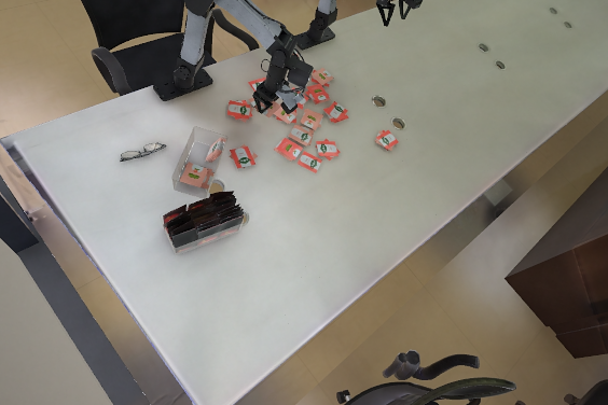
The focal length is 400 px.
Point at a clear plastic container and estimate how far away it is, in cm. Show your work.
Pixel: (194, 154)
Edge pixels: (186, 193), (210, 130)
Apparent span = sqrt((210 - 186)^2 + (193 - 130)^2) = 67 px
Actual span: about 22.3 cm
Distance = focal length * actual span / apparent span = 400 * 22.3 / 67 = 133.1 cm
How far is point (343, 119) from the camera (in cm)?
157.1
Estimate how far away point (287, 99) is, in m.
1.280
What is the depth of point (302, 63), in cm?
120.0
